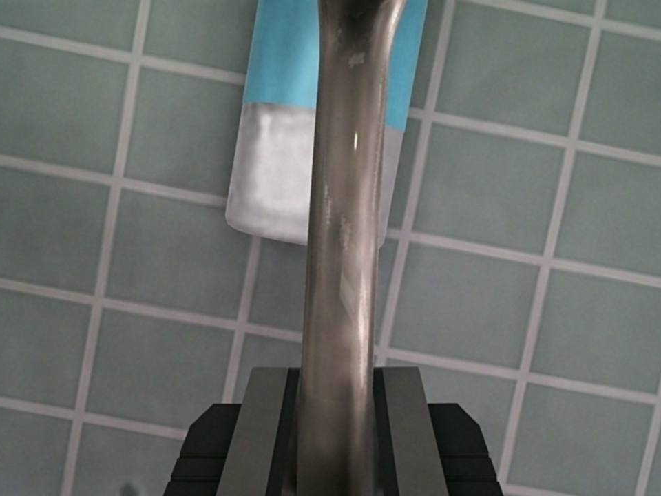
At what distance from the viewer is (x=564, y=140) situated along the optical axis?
0.691 feet

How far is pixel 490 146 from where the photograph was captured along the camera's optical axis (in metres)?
0.210

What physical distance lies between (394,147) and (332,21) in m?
0.095

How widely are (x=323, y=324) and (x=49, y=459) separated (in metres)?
0.175

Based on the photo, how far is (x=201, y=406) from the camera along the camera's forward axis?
0.712ft

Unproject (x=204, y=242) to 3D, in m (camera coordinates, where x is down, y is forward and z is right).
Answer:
(-0.002, 0.212, -0.041)

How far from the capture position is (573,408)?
218 mm

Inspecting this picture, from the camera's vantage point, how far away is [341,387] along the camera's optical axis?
0.081m

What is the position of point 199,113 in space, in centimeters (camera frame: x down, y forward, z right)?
(-4.3, 20.9, -4.1)

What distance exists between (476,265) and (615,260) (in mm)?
46

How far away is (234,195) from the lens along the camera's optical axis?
17.6 centimetres

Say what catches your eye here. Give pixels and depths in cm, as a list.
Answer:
- silver ladle [329,324]: 8.1 cm

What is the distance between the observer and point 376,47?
81 mm

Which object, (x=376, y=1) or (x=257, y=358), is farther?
(x=257, y=358)

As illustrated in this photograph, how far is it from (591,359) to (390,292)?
7.1 cm

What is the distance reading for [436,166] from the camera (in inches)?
8.30

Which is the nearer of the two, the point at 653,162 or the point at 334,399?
the point at 334,399

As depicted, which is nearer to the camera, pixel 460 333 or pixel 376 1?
pixel 376 1
